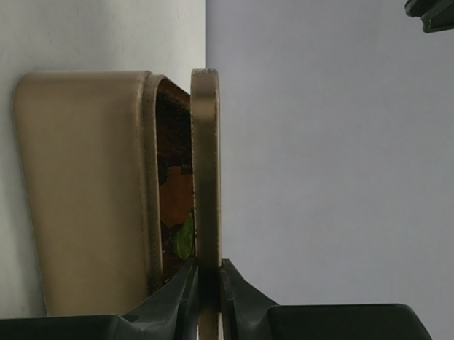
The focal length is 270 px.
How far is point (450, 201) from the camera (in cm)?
70.5
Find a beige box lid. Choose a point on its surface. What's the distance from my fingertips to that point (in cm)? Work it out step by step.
Where the fingertips would meet: pixel (208, 256), depth ~ 14.7 cm
Beige box lid: pixel (211, 317), depth ~ 14.0 cm
Ahead = object depth - fingertip depth = 14.0 - 14.7 = -0.7 cm
Right of the fingertips ~ 0.2 cm
Down from the fingertips ~ 3.0 cm
Straight-line distance = sqrt(ahead**2 + right**2 + down**2) = sqrt((-0.7)**2 + 0.2**2 + 3.0**2) = 3.1 cm
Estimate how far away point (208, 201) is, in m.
0.124
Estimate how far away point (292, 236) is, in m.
0.761
